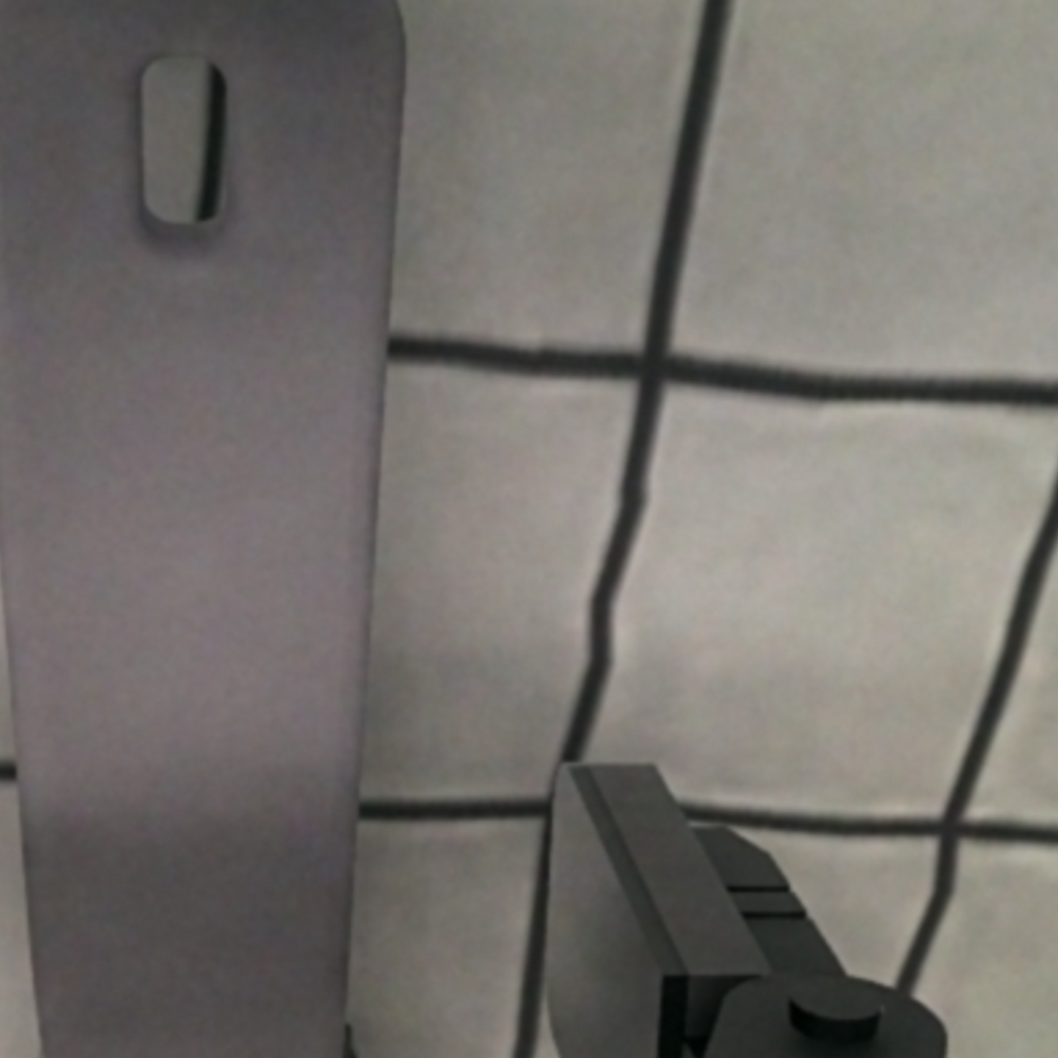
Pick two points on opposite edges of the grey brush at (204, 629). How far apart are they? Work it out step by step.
Physical size ~ 2.4 cm
Edge pixels: (6, 629), (370, 629)
Size in the image = 370 - 6 = 364 px
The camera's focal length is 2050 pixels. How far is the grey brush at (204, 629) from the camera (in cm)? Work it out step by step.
Distance from the camera = focal length * physical size / size in the image = 2050 * 2.4 / 364 = 13.5 cm
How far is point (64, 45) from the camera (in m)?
0.112
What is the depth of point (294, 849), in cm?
14.6
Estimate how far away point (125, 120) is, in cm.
11.5
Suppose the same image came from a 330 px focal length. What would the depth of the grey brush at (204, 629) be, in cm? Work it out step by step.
Distance from the camera = focal length * physical size / size in the image = 330 * 2.4 / 364 = 2.2 cm
